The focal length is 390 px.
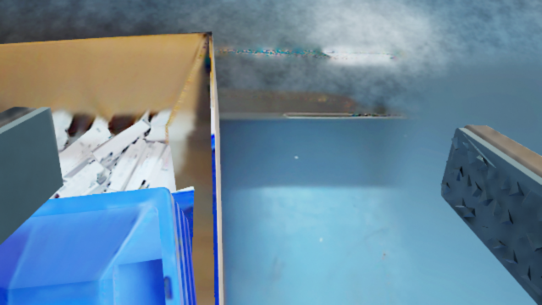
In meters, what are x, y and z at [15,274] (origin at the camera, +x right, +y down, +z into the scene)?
(-0.313, 0.149, 0.480)

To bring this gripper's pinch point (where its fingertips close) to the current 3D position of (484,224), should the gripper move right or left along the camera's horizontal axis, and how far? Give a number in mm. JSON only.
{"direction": "right", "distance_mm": 48}

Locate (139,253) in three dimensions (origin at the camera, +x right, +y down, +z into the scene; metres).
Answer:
(-0.156, 0.120, 0.462)

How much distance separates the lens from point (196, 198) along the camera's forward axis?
2.245 feet

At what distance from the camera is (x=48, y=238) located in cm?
39.1

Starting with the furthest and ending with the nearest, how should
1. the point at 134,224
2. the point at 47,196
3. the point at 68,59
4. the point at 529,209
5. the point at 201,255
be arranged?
the point at 201,255, the point at 68,59, the point at 134,224, the point at 47,196, the point at 529,209

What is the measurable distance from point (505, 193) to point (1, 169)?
9.5cm

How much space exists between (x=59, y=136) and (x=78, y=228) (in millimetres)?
318

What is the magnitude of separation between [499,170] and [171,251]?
0.30 meters

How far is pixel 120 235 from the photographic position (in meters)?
0.40

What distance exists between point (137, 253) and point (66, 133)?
293 millimetres

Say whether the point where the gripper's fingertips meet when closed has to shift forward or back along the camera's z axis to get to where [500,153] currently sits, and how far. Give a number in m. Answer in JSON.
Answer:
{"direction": "back", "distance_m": 0.018}

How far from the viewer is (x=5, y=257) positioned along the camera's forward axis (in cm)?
42.4

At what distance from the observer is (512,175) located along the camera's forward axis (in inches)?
2.82

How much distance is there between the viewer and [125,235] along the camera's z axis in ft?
1.33

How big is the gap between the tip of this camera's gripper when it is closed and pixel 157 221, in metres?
0.31

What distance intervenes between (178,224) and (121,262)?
6.14 inches

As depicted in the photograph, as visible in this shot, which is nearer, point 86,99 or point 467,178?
point 467,178

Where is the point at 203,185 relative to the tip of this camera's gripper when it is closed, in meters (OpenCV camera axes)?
(-0.116, 0.057, 0.600)

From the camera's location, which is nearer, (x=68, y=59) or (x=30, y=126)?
(x=30, y=126)

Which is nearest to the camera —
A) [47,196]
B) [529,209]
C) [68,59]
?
[529,209]

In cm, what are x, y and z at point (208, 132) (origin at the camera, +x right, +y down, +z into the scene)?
(-11.3, -3.6, 70.9)

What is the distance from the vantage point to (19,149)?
0.08m

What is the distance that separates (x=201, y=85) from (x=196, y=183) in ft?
0.64

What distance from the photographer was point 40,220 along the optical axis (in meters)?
0.35

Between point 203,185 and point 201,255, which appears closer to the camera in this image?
point 201,255

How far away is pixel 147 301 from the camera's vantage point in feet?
1.56
